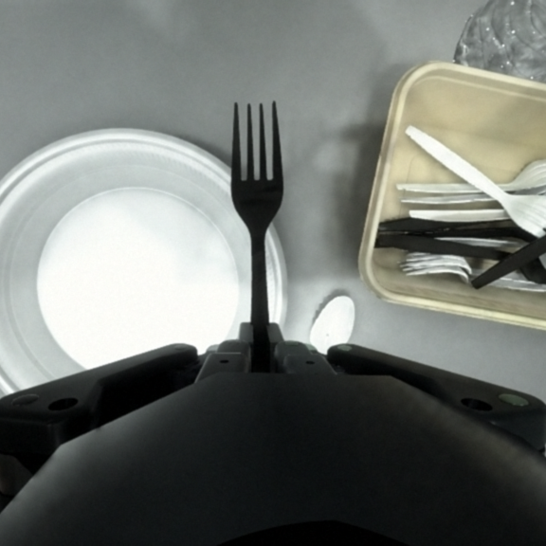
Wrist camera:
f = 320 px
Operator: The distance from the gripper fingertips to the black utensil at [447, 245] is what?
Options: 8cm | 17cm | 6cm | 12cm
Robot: 17cm
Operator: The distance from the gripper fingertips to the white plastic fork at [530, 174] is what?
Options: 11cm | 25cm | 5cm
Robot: 25cm
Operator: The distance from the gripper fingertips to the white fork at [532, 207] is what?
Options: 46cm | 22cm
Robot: 22cm
